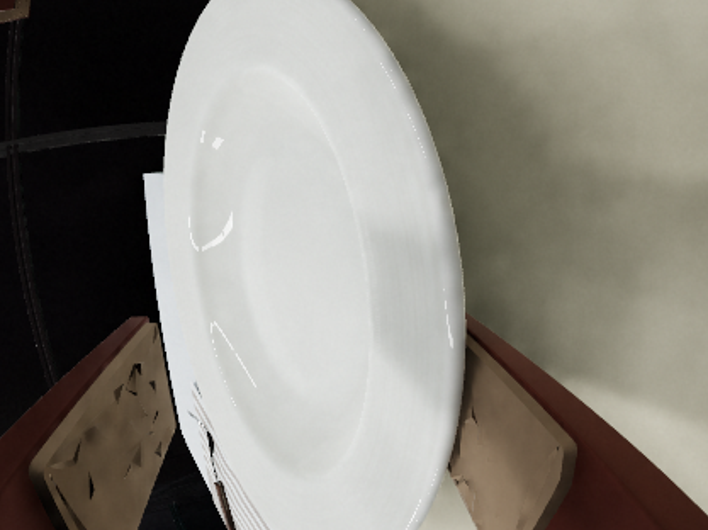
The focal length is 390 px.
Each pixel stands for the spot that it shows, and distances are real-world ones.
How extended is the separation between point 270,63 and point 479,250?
73mm

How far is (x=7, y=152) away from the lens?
2.416 ft

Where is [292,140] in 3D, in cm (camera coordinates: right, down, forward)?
(-2.1, -4.5, 13.4)

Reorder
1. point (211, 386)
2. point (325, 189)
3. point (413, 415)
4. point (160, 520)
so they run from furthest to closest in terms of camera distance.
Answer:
point (160, 520) → point (211, 386) → point (325, 189) → point (413, 415)

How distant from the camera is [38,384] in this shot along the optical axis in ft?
3.532

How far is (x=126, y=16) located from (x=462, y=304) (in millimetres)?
1654

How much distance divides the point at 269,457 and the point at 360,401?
6.2 centimetres

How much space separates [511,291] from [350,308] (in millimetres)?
52

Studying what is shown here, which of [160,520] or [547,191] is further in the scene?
[160,520]

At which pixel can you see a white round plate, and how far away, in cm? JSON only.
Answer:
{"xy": [325, 447], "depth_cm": 12.7}

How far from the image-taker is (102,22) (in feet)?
3.402

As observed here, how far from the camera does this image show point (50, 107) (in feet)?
3.266

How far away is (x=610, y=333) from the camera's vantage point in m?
0.064

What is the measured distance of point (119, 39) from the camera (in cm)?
110.3

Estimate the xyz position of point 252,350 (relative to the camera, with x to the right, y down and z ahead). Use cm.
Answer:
(-5.2, 4.4, 19.0)

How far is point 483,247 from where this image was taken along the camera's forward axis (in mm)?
88

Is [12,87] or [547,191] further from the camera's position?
[12,87]

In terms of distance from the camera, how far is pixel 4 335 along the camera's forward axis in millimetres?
977
